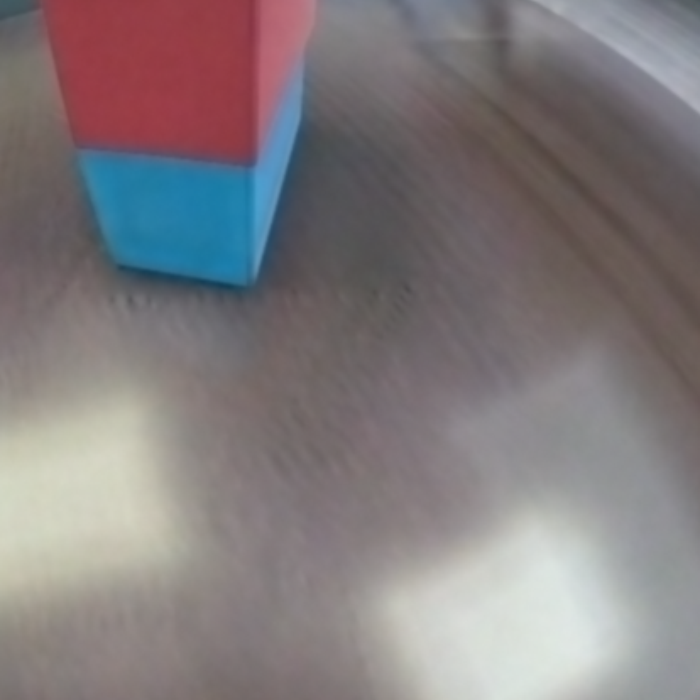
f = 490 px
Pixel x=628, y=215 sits 4.7 inches from the camera.
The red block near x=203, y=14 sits 1.7 inches from the camera.
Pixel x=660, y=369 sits 3.6 inches from the camera.
